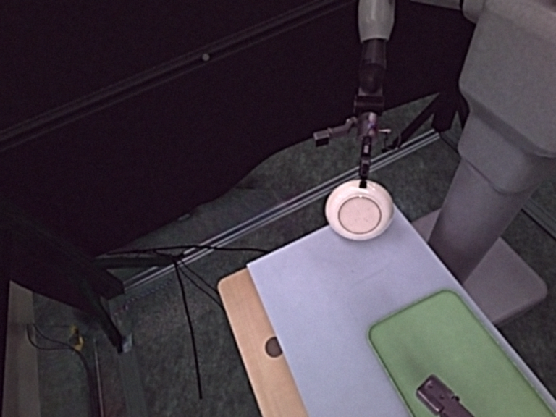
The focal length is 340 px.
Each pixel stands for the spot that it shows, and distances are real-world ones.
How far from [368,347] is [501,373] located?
286 millimetres

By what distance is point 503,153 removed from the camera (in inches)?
26.55

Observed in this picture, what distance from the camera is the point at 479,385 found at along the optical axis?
0.750m

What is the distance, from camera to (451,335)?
2.675 ft

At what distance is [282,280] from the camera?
968 mm

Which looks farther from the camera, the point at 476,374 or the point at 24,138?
the point at 24,138

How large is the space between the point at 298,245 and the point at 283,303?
183mm

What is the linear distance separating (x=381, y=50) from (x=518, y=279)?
0.964 meters

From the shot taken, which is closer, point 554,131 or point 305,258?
point 554,131

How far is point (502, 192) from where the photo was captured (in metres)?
0.754

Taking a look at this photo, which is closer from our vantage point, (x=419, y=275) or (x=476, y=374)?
(x=476, y=374)

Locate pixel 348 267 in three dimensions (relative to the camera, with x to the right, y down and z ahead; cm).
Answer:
(19.9, 16.7, 95.9)

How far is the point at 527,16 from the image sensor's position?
1.656 feet

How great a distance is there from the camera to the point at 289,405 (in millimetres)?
811

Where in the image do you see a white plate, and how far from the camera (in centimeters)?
(342,210), 89.9 centimeters

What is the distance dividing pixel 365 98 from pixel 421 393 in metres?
0.726

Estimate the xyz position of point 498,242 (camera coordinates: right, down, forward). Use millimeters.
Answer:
(859, 134, 1323)

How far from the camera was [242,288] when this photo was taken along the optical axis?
3.275ft
